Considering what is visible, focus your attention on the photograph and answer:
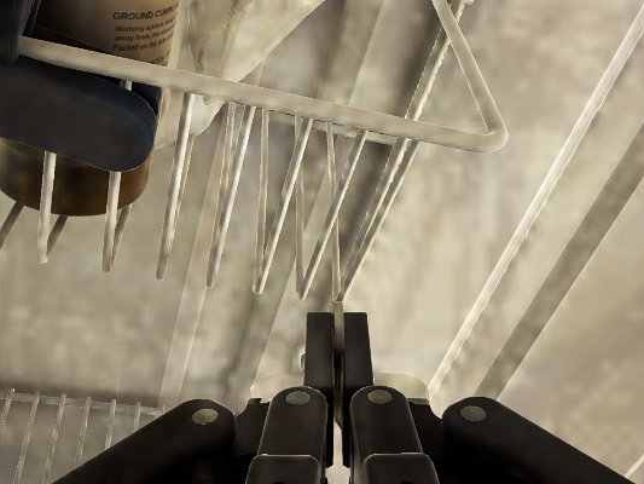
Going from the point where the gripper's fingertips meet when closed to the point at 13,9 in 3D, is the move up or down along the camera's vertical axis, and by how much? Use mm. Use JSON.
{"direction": "up", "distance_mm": 69}

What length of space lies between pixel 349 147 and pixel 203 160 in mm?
63

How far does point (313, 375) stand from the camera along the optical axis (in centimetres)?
16.1

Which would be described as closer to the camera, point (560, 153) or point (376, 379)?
point (376, 379)

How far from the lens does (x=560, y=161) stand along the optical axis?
13.05 inches

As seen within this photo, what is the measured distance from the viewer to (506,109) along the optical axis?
12.13 inches

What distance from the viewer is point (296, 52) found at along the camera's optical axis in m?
0.293

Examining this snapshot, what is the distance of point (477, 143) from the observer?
172 mm

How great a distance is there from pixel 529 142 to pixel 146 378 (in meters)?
0.235

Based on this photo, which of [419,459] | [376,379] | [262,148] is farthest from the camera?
[262,148]

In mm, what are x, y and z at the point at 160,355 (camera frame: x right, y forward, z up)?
(-86, 388, -60)

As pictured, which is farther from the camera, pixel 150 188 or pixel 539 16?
pixel 150 188

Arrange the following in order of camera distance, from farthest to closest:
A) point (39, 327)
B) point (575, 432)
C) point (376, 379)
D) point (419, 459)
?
point (575, 432) > point (39, 327) > point (376, 379) > point (419, 459)

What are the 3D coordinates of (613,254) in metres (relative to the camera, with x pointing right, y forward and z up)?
(0.149, 0.371, -0.006)

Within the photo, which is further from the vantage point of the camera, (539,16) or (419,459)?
(539,16)

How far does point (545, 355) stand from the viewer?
416 millimetres

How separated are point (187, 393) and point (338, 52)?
0.223 metres

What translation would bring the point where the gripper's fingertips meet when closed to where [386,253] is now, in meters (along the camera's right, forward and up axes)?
(0.027, 0.158, 0.021)

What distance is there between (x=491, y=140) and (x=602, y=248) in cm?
22.0

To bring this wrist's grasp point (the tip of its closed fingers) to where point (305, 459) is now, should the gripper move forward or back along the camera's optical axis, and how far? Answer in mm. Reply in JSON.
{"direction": "back", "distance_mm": 69}

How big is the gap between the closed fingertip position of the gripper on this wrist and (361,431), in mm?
57

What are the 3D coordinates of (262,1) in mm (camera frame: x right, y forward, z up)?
(-19, 231, 76)

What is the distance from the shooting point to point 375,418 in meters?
0.143

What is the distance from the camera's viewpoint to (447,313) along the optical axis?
1.258ft

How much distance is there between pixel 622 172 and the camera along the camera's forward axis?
13.49 inches

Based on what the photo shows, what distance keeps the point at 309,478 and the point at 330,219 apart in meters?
0.080

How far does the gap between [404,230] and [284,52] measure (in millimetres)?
103
